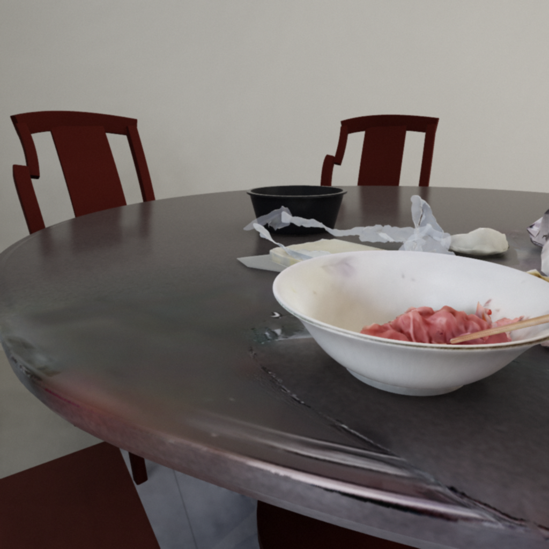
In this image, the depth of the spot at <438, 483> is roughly 18.5 centimetres.
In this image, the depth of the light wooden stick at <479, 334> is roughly 24.0 centimetres.
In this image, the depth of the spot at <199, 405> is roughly 24.0 centimetres.
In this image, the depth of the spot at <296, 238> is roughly 65.1 centimetres.
